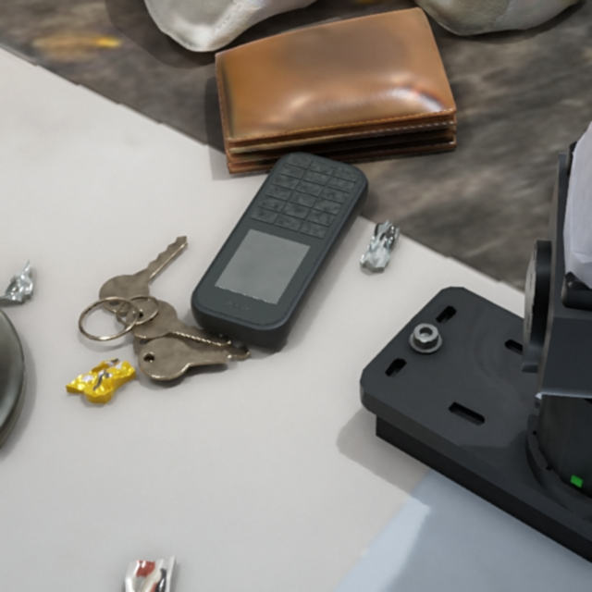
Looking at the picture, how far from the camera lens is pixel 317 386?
636mm

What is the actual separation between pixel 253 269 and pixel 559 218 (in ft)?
0.729

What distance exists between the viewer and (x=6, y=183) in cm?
72.4

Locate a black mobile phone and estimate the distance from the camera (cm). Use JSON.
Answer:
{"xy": [291, 267], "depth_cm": 66.1}

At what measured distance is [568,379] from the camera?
1.541ft

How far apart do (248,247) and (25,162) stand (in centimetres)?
13.3

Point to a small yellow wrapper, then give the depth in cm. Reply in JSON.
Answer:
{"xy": [100, 389], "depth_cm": 63.2}

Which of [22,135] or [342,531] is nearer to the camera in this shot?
[342,531]

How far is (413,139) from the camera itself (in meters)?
0.725

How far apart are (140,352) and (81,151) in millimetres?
140

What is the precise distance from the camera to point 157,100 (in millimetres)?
762

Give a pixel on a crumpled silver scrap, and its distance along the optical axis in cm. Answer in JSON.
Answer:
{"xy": [18, 286], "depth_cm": 67.3}

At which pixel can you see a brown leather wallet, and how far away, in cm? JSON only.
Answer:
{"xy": [295, 82], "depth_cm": 72.3}

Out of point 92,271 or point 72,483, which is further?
point 92,271

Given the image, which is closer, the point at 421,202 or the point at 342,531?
the point at 342,531

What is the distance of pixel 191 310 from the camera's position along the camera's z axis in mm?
653

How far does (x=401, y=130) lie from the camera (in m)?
0.718

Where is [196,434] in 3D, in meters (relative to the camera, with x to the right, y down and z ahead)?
(-0.040, 0.056, 0.620)

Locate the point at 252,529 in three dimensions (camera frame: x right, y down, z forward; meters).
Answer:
(-0.017, 0.090, 0.589)

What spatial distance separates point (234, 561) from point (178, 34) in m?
0.304

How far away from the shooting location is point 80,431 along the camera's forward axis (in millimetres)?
623
